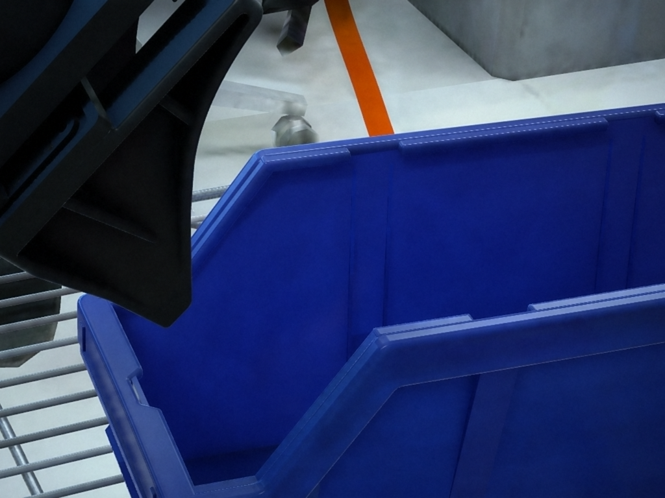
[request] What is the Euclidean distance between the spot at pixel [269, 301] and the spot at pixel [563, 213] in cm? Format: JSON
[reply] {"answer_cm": 13.5}
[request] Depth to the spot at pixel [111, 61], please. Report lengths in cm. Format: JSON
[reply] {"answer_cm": 53.1}
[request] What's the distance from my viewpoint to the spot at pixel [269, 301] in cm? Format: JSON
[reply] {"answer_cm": 70.5}
